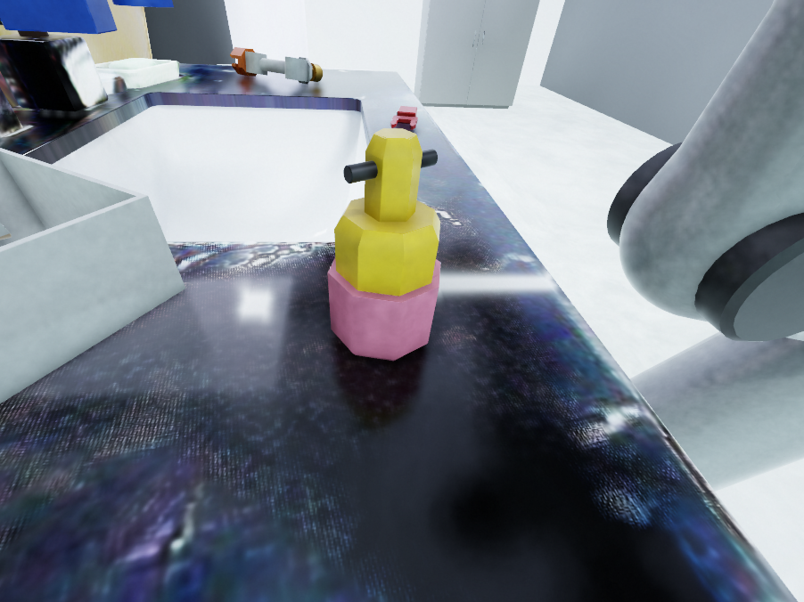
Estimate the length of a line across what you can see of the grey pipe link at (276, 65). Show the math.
Actual size ~ 14.4 cm
Edges: (238, 60), (322, 72)
Apparent size = sqrt((322 - 238)**2 + (72 - 60)**2) = 85 px
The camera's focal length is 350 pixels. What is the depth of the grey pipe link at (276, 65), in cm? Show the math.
Depth = focal length * actual size / apparent size = 350 * 14.4 / 85 = 59.3 cm
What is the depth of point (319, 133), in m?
0.547
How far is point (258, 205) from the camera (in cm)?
54.7
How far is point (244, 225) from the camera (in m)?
0.529
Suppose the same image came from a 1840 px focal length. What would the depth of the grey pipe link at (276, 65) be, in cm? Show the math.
Depth = focal length * actual size / apparent size = 1840 * 14.4 / 85 = 311.7 cm
